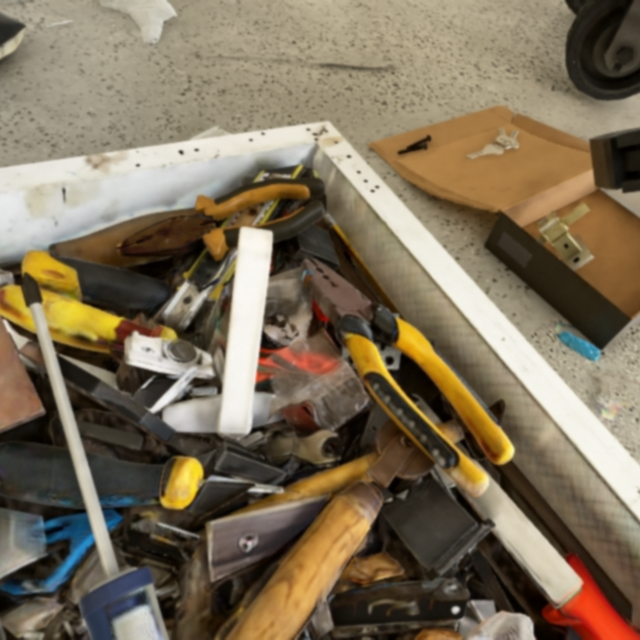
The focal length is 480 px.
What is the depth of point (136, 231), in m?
0.32
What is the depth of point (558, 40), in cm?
81.2
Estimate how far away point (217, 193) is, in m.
0.36
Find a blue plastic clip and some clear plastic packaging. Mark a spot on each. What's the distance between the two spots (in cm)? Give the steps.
Blue plastic clip: at (83, 541), depth ≈ 21.7 cm
Clear plastic packaging: at (312, 386), depth ≈ 27.2 cm
Difference in the image plane ≈ 11.7 cm
Depth difference = 27.2 - 21.7 = 5.5 cm
Distance = sqrt(difference in the image plane^2 + depth difference^2) = sqrt(11.7^2 + 5.5^2) = 12.9 cm
